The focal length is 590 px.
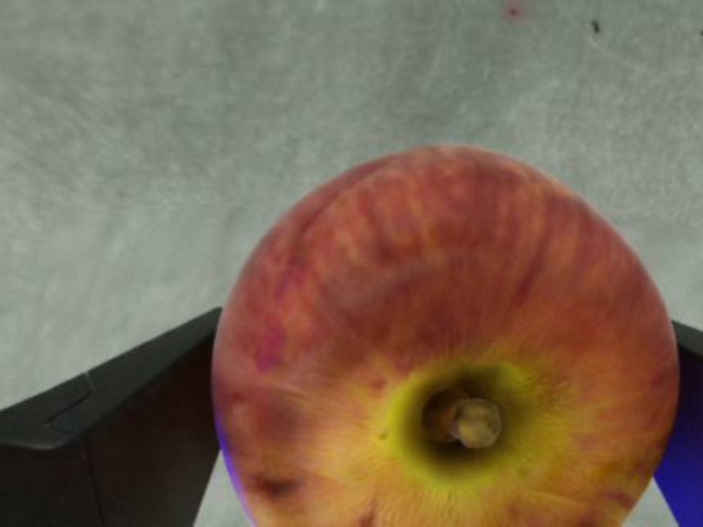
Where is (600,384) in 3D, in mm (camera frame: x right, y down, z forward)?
(31, 15, 72)

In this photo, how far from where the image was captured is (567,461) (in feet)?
0.245

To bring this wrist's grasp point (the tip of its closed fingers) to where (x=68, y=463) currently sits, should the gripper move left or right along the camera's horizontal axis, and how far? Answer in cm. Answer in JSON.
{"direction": "left", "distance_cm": 3.9}

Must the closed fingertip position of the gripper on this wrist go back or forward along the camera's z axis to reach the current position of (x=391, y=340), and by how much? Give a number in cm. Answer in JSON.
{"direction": "back", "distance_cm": 4.2}

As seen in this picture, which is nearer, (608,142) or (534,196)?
(534,196)

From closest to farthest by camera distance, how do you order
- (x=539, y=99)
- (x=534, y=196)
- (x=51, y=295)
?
(x=534, y=196), (x=51, y=295), (x=539, y=99)

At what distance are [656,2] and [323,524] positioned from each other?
0.866ft

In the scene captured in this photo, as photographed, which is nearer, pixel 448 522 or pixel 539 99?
pixel 448 522

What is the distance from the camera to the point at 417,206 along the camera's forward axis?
70mm

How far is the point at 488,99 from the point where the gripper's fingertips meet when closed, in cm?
16.0

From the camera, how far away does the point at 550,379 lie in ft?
0.241

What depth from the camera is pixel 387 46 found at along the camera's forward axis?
0.235m

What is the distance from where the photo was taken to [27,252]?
8.76 inches

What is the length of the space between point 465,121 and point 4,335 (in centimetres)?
19.6

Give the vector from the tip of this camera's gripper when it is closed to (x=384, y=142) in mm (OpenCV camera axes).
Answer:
(2, -62, 126)

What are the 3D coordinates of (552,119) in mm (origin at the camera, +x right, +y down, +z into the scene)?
(84, -61, 247)

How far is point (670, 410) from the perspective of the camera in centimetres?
7.6

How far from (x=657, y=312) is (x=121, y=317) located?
20.1 centimetres

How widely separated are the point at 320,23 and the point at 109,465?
202mm

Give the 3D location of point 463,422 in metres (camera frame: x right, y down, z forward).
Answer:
(0.014, 0.020, 0.075)

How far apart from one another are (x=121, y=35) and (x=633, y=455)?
21.9 centimetres

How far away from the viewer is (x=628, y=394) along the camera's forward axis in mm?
73

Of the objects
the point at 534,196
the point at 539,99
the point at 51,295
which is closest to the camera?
the point at 534,196

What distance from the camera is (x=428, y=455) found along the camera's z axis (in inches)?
3.21

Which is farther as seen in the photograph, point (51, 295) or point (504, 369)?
point (51, 295)

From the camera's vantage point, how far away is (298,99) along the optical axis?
0.232 metres

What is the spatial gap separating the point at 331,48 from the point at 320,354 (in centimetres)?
18.9
